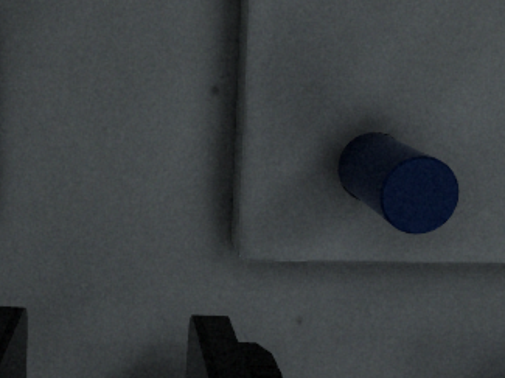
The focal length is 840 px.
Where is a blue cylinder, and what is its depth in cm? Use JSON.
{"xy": [410, 182], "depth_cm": 16.9}
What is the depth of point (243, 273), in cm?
22.5
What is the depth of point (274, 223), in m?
0.21
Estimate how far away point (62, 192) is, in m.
0.22
